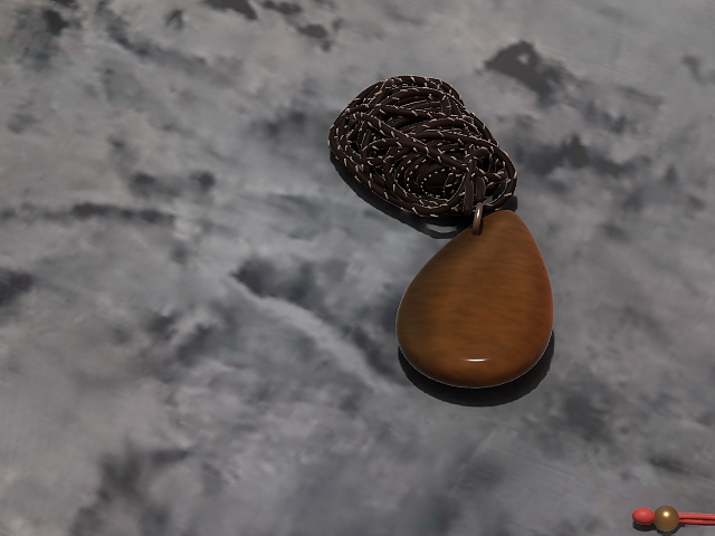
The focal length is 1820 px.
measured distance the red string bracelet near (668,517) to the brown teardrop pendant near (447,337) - 5 centimetres
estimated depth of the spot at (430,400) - 30 centimetres
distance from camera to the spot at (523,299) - 30 centimetres
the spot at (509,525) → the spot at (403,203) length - 7 centimetres
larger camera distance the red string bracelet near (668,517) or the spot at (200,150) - The spot at (200,150)
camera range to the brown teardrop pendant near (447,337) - 30 centimetres
